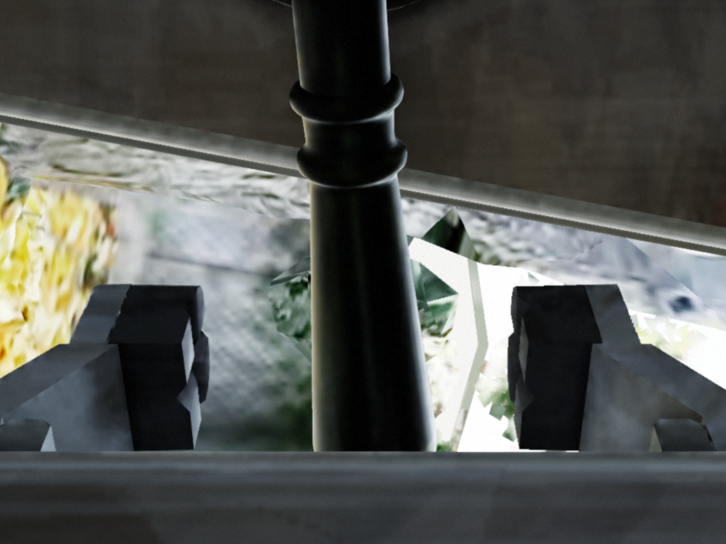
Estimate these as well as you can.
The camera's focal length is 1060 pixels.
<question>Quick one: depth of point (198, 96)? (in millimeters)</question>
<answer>213 mm</answer>
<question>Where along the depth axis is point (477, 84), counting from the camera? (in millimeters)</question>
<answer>210 mm</answer>
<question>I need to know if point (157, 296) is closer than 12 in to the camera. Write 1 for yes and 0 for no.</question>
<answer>1</answer>
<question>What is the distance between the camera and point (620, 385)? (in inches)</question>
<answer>5.2 in</answer>
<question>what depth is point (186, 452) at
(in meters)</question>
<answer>0.105 m</answer>
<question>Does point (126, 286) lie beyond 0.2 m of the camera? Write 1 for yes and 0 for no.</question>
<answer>0</answer>
